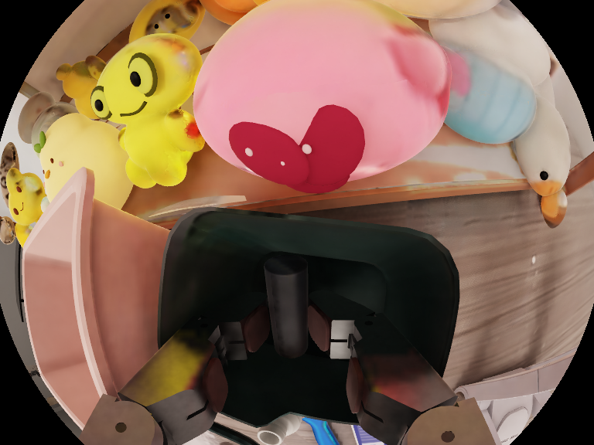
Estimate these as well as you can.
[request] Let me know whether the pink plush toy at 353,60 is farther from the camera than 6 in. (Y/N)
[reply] N.
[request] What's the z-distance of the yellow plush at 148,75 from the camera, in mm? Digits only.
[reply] 108
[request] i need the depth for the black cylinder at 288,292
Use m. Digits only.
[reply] 0.133
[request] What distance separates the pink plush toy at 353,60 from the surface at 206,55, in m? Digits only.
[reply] 0.358
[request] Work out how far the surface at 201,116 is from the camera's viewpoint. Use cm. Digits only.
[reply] 11.2
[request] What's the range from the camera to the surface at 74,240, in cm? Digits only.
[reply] 6.6
